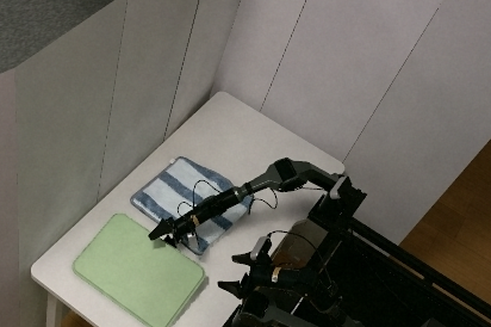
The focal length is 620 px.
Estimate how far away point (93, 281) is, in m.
1.960
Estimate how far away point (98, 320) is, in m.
1.902
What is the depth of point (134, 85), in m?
1.871
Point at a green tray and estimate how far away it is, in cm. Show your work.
Pixel: (128, 254)
Edges: (94, 237), (184, 304)
Apparent size = sqrt((184 - 94)^2 + (304 - 237)^2) = 112 px
Real size: about 36.7 cm
Distance from the camera = focal length * real size / apparent size = 620 * 36.7 / 112 = 203.2 cm
